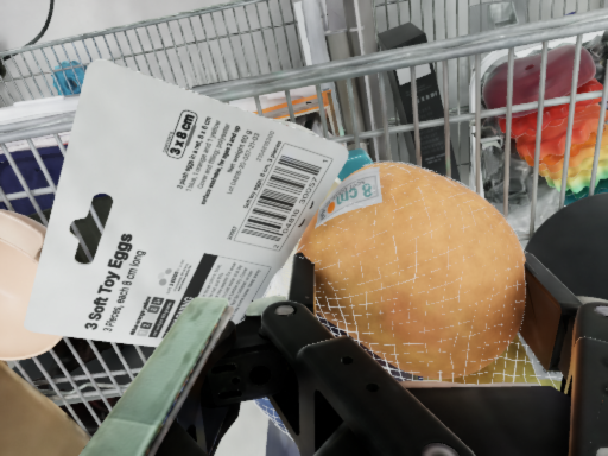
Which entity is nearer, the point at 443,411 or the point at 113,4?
the point at 443,411

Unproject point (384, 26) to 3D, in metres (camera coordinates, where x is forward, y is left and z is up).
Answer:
(0.959, -0.164, 0.412)

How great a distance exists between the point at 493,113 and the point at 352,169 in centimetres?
11.4

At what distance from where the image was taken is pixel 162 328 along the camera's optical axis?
0.173m

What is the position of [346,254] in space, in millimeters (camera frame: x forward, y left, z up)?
(143, -13, -8)

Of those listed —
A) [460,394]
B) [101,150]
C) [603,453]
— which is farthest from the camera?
[101,150]

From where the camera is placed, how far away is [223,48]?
0.985 m

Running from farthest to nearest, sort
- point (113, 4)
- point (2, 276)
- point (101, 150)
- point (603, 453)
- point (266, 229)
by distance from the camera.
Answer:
point (113, 4), point (2, 276), point (266, 229), point (101, 150), point (603, 453)

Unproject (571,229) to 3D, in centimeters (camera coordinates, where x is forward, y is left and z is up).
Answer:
(31.2, -17.9, -0.1)

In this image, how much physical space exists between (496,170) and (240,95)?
65.8 cm

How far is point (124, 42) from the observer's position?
0.981m

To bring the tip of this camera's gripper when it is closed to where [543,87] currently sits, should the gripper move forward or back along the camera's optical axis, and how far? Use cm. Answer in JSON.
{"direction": "forward", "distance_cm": 12.5}

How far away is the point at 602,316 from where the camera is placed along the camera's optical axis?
114 mm

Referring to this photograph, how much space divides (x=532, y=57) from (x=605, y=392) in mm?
751

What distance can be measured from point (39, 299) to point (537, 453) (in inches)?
5.72

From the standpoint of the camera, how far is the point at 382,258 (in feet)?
0.456

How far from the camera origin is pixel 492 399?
0.301 feet

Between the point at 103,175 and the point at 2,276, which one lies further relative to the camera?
the point at 2,276

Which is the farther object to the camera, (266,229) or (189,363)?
(266,229)

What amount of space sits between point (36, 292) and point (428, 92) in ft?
2.354

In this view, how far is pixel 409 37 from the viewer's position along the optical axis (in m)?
0.734

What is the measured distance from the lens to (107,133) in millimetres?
121

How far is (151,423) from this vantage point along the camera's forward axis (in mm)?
78

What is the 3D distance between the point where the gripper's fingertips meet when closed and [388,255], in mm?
35

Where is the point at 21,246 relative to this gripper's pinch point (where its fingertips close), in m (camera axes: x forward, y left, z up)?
(0.129, 0.218, 0.004)

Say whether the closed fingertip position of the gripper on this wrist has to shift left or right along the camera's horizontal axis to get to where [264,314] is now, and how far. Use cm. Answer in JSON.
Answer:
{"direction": "left", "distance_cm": 4.7}

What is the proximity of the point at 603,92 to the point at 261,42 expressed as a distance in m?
0.794
